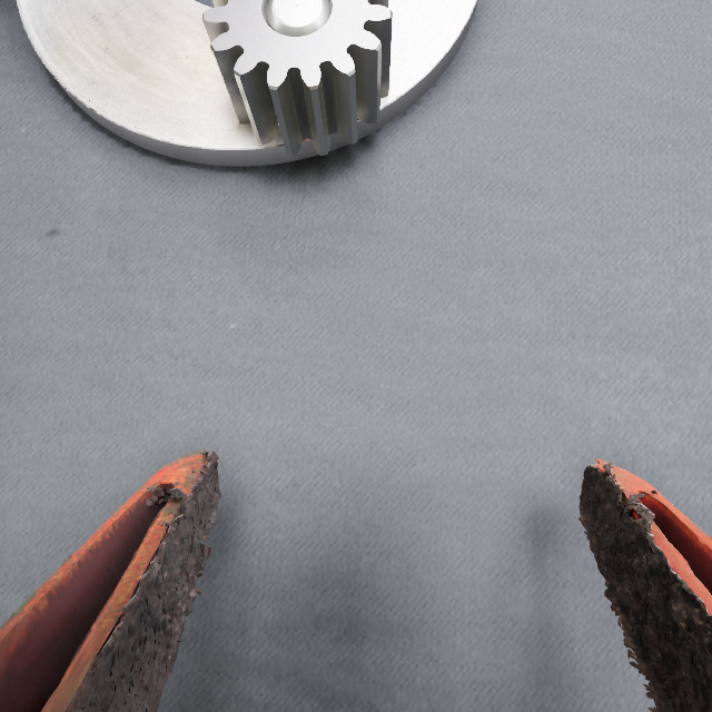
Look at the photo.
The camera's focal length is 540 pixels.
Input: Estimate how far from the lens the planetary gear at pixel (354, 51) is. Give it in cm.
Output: 11.9 centimeters
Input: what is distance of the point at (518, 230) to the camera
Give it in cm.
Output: 14.2 centimeters
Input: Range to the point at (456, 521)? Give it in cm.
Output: 12.7 centimeters
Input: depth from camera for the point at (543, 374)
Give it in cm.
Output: 13.4 centimeters
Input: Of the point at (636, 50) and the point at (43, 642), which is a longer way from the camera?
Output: The point at (636, 50)
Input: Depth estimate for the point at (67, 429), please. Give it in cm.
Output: 13.4 centimeters
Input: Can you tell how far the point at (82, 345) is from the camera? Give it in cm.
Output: 13.9 centimeters
